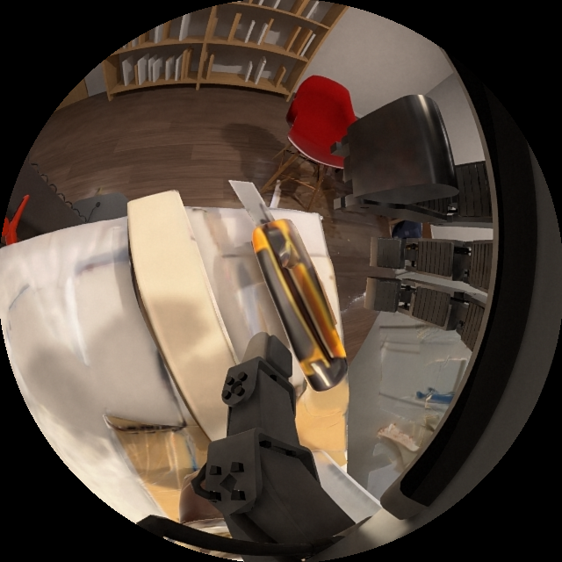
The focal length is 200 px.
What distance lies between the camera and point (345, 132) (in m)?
1.050

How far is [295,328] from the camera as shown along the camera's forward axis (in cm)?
14.7

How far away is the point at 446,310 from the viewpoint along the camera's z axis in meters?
0.085

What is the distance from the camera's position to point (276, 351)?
9.0 centimetres

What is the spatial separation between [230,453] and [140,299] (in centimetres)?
14.8

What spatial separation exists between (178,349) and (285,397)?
0.092m

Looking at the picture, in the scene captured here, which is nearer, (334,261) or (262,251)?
(262,251)

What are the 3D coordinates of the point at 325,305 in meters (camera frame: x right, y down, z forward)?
(0.037, 0.020, 0.160)

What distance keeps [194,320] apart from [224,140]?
1.720 m

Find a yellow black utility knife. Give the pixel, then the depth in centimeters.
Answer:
(306, 323), 15.0 centimeters

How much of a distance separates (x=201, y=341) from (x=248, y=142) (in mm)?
1765

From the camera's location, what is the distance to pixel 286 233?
16.2 cm

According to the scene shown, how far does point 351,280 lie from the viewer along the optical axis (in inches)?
58.31

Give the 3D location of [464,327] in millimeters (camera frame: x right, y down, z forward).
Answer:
(96, 25, 68)

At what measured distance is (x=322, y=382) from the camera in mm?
148

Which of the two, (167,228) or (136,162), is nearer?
(167,228)

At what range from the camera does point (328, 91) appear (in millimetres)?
814

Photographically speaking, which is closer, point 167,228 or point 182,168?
point 167,228
